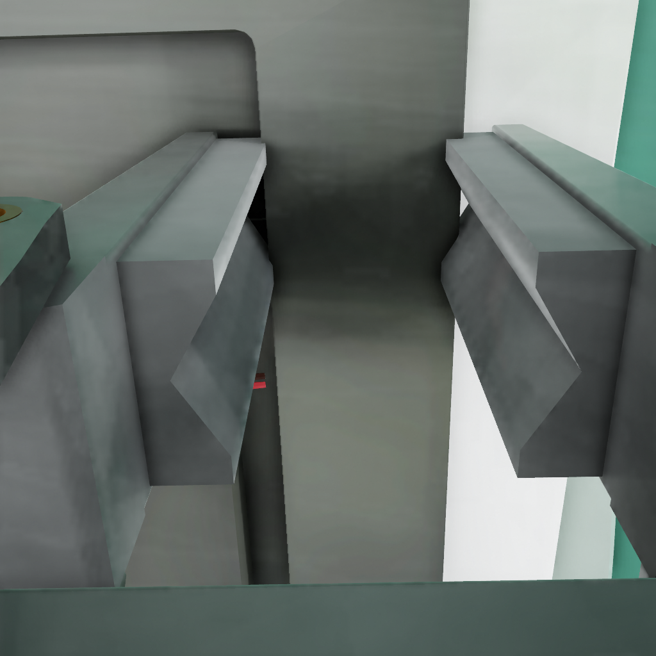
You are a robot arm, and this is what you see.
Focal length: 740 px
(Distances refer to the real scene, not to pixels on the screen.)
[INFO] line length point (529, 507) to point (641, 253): 114mm
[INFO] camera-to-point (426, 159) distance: 104mm
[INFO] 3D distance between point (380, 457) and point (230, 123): 59mm
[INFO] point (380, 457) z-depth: 125mm
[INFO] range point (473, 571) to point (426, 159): 103mm
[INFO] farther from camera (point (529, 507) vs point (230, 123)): point (529, 507)
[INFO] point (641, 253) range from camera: 56mm
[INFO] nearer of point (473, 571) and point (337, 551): point (337, 551)
